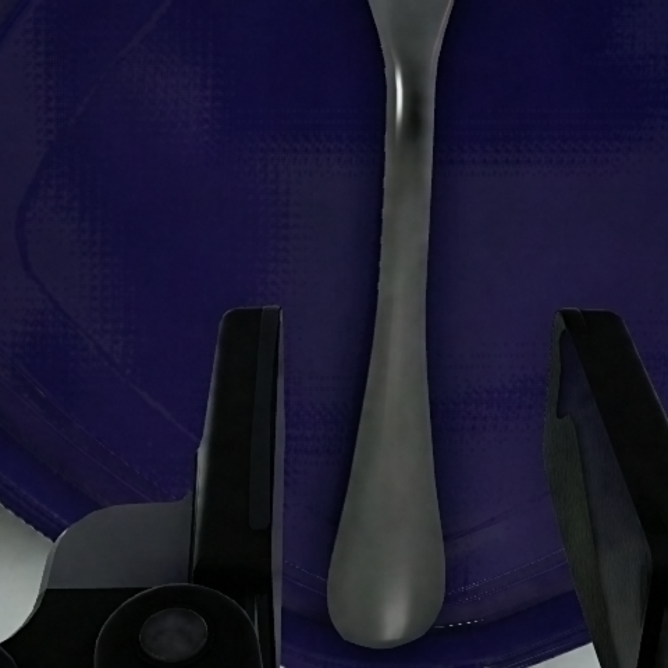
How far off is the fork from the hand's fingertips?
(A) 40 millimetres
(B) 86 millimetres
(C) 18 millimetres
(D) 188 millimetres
(B)
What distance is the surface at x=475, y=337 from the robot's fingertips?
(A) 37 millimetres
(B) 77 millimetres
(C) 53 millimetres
(C)
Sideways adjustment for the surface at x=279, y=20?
19 millimetres to the left
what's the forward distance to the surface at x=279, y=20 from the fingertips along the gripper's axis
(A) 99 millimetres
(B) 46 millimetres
(B)
